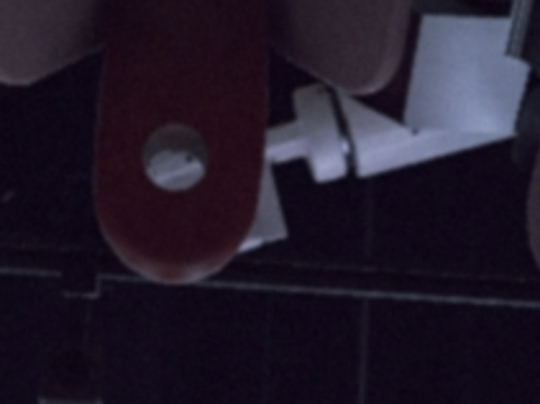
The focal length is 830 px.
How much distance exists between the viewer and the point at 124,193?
0.111 meters

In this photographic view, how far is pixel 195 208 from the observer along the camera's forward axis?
4.42 inches

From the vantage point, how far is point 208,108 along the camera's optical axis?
0.376 ft

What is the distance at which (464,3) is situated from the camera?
0.109 m

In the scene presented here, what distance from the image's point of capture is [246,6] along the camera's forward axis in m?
0.121

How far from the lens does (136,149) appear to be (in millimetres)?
112

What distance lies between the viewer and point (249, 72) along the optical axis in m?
0.117

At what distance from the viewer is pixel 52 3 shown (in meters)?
0.111

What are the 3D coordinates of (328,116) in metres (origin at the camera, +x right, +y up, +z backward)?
(0.037, 0.055, -0.548)

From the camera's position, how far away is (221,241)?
0.112 metres
